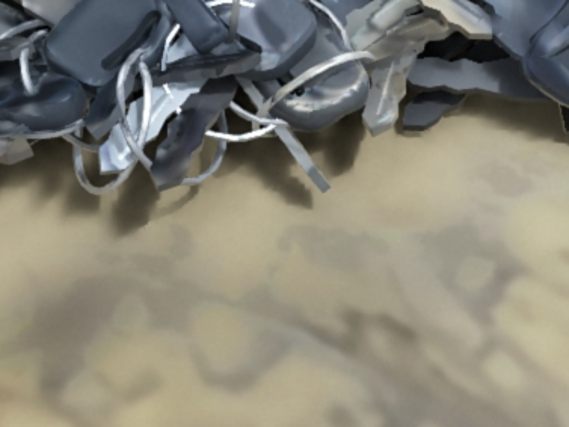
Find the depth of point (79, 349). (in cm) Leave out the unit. 30.8
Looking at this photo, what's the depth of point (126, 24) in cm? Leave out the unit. 32.2
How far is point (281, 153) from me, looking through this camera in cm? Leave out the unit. 33.9
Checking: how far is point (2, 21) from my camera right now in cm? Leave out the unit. 33.1
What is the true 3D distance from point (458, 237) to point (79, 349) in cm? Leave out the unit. 7.6
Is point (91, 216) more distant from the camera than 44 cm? No
